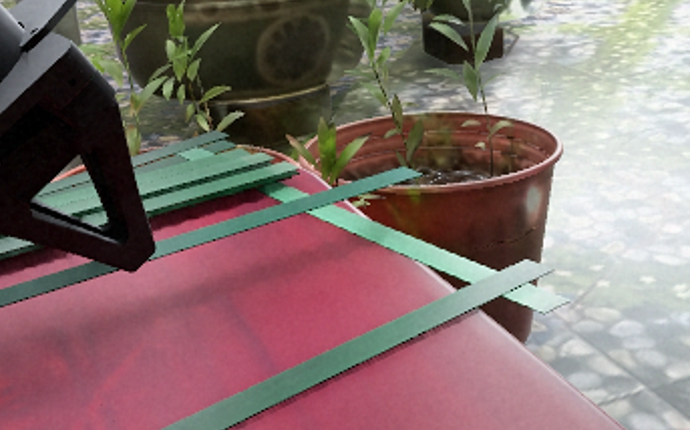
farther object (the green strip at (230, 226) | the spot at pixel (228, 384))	The green strip at (230, 226).
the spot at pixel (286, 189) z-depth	53.4 centimeters.
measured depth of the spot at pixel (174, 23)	110.2 centimeters.
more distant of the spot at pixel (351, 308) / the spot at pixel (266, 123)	The spot at pixel (266, 123).
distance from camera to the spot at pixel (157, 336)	39.4 centimeters.
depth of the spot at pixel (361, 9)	226.4 centimeters.
